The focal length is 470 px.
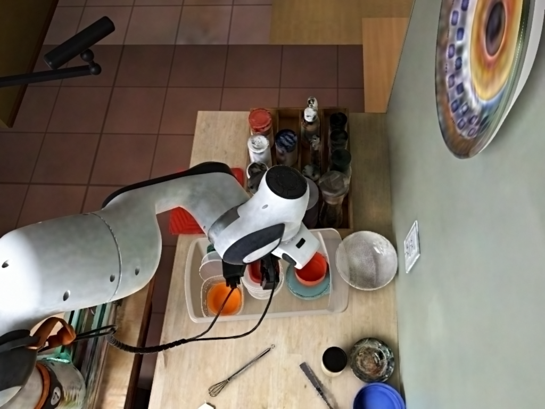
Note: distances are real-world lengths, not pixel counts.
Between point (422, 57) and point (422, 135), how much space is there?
0.489ft

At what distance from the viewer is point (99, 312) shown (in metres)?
1.12

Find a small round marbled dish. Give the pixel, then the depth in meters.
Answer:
(367, 351), 1.035 meters

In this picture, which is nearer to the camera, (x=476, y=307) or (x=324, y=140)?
(x=476, y=307)

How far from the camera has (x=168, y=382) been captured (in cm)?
103.8

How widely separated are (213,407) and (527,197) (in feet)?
2.65

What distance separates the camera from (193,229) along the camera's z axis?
1.19m

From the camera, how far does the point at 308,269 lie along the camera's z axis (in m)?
1.11

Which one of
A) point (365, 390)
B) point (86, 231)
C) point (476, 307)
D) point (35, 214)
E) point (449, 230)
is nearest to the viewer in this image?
point (86, 231)

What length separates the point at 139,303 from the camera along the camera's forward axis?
1169mm

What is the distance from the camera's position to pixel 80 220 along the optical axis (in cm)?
52.6

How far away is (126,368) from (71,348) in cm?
13.6

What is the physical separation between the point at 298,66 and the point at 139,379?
1.74m

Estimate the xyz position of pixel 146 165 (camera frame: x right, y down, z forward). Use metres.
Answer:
(-0.628, -0.193, 2.342)

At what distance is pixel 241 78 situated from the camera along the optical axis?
8.350 feet

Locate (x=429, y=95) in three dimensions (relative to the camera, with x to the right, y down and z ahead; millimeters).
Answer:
(275, -191, 824)

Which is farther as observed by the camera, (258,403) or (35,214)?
(35,214)

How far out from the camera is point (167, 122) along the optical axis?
2.45 meters
